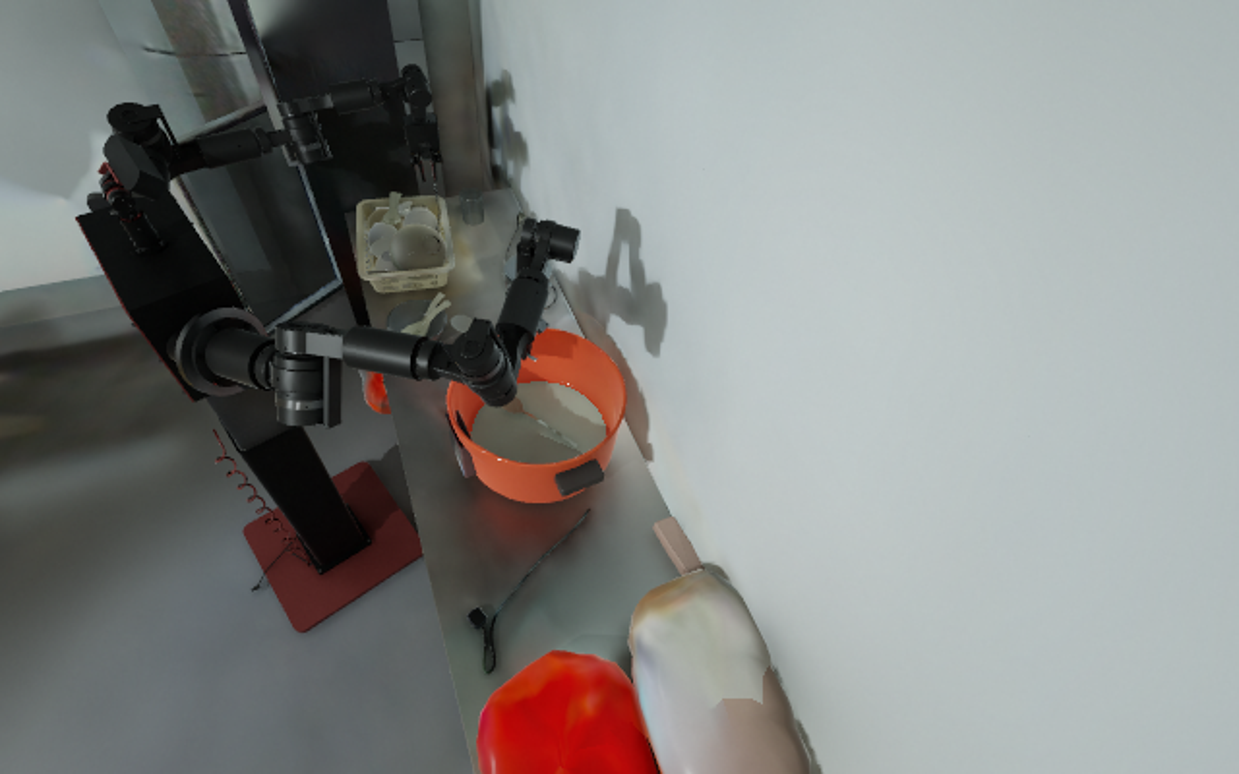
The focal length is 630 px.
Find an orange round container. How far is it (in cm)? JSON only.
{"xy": [597, 401], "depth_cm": 171.1}
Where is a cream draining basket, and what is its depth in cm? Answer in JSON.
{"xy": [362, 208], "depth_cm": 204.3}
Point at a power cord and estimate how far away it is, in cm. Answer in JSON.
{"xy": [475, 620], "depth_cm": 135.6}
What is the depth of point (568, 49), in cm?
145.1
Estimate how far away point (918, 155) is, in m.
0.625
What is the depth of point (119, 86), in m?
2.199
